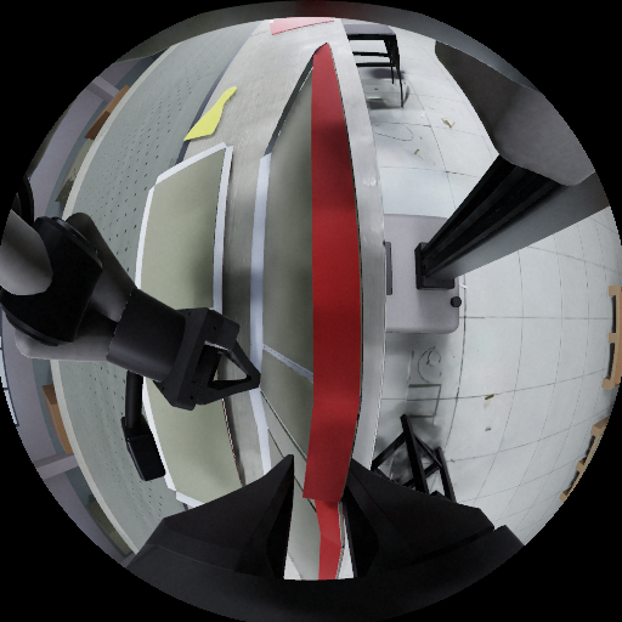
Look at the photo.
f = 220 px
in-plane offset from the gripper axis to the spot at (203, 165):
left 15.9 centimeters / up 28.7 centimeters
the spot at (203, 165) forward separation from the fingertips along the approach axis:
15.3 centimeters
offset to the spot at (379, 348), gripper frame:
right 5.9 centimeters / up 4.1 centimeters / forward 10.1 centimeters
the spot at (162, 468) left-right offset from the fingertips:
left 11.3 centimeters
